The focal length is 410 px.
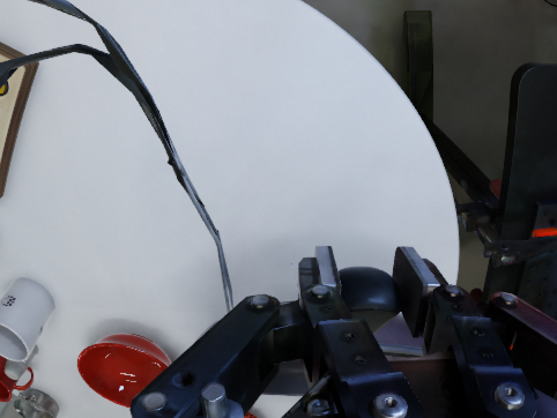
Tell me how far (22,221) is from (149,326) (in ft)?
0.776

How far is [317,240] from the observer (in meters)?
0.485

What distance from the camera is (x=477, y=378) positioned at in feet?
0.242

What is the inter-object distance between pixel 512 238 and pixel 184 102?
1.335ft

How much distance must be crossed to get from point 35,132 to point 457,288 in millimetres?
469

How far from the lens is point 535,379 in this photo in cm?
10.0

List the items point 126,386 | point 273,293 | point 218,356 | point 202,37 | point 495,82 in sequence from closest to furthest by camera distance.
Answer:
point 218,356, point 202,37, point 273,293, point 126,386, point 495,82

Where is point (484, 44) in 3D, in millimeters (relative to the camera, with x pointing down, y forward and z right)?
(-480, 1019, 580)

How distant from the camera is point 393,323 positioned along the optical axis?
35.3 cm

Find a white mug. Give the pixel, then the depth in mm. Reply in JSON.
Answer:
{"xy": [23, 331], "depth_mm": 466}

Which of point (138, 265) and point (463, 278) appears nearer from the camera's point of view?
point (138, 265)

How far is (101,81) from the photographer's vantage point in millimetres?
395

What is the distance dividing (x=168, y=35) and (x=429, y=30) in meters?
0.823

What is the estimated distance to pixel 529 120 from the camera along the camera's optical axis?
1.237 ft

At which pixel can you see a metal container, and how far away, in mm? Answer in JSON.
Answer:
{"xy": [29, 404], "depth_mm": 702}

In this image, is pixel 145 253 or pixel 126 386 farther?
pixel 126 386

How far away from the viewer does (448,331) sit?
101 mm

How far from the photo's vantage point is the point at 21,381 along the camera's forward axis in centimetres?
67.0

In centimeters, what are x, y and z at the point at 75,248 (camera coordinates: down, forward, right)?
(4.8, 50.2, -26.9)
